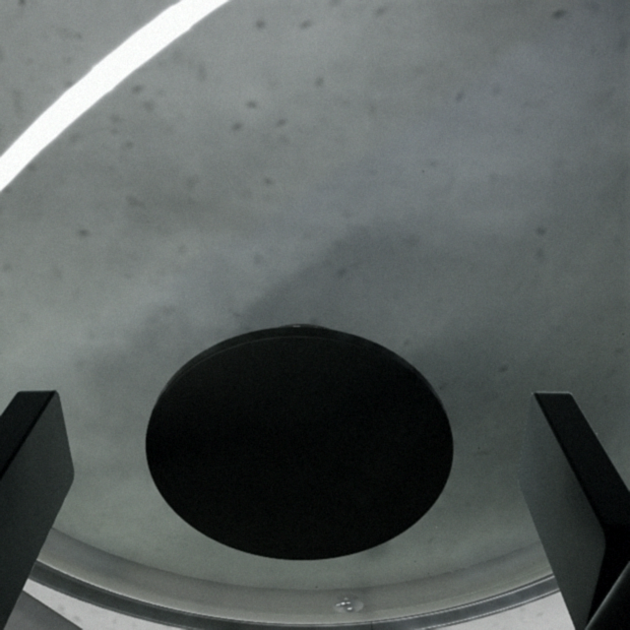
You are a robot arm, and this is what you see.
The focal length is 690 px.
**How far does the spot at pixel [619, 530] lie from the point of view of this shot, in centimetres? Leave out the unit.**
9.3

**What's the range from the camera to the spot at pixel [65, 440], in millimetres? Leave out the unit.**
129

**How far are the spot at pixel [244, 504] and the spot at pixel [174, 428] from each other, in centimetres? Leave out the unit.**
2.2

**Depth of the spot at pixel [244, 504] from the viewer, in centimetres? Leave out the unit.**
13.4

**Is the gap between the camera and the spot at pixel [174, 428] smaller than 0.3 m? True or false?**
True.

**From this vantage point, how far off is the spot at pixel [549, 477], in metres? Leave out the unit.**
0.115

